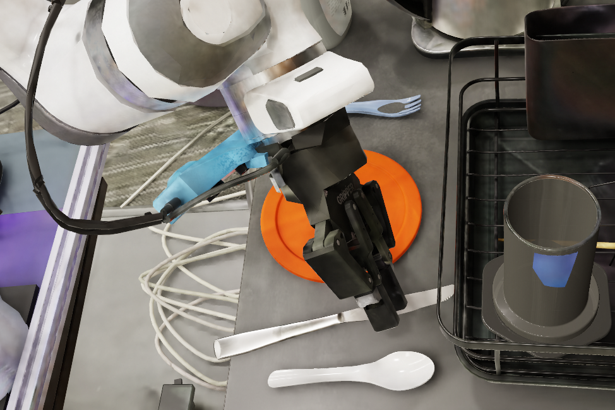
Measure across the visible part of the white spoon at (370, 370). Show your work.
True size ≈ 13.4 cm
Edges: (275, 370), (434, 370)
Apparent size = 434 - 275 = 159 px
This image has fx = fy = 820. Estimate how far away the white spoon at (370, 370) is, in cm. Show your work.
Distance = focal length × true size / apparent size = 820 × 13.4 / 159 = 69.1 cm
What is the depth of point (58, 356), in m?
0.870
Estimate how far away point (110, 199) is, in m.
2.023
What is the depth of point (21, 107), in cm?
230.0
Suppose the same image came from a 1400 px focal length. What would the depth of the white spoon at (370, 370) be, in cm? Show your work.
Distance = focal length × true size / apparent size = 1400 × 13.4 / 159 = 118.0 cm
